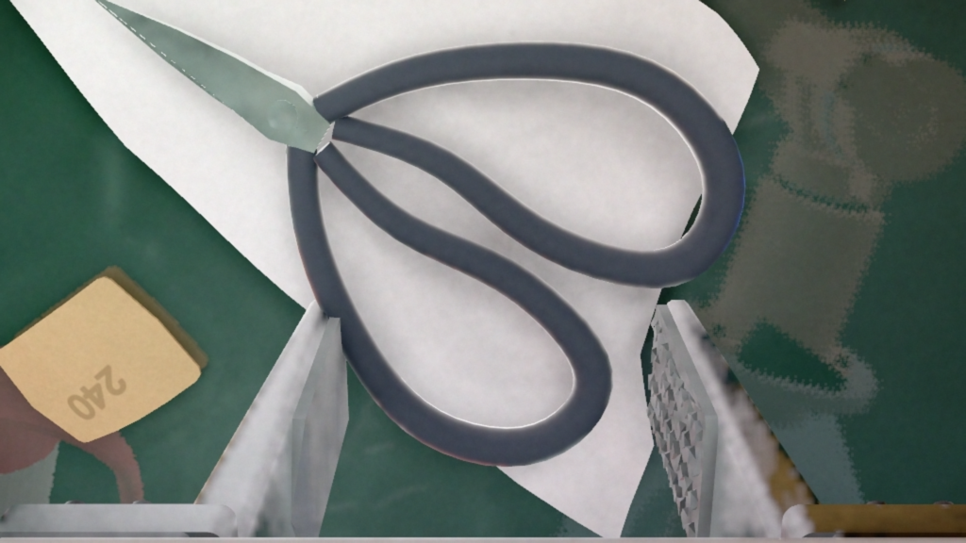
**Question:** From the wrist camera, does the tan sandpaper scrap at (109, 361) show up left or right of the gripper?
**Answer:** left

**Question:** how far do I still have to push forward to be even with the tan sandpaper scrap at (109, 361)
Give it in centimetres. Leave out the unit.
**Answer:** 1.4

